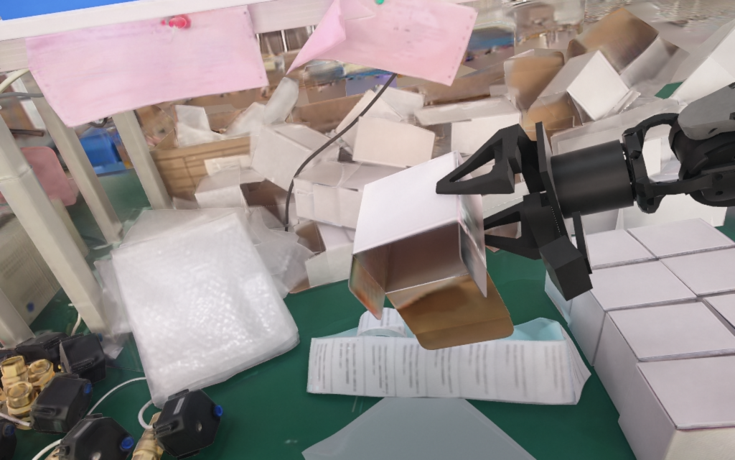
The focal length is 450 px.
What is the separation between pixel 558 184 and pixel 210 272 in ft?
1.79

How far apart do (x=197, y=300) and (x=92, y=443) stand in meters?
0.23

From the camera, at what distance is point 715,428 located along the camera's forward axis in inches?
15.66

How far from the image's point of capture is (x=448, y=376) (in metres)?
0.55

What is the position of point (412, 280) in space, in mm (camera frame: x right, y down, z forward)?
(46, 52, 461)

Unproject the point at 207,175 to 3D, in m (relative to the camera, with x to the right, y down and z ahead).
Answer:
(-0.353, -0.120, 0.987)

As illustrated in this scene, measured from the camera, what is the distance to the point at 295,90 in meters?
0.98

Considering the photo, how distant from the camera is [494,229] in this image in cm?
84.7

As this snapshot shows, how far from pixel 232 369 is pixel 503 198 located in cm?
47.5

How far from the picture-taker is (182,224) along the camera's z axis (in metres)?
0.81

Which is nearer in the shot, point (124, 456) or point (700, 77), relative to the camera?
point (124, 456)

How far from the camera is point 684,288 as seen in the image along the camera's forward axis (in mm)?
546

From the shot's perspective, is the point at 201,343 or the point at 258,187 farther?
the point at 258,187

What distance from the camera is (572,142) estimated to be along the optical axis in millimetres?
812

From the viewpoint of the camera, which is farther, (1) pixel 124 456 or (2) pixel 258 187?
(2) pixel 258 187

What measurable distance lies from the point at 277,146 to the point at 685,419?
0.75 meters

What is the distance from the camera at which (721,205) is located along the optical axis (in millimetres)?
342

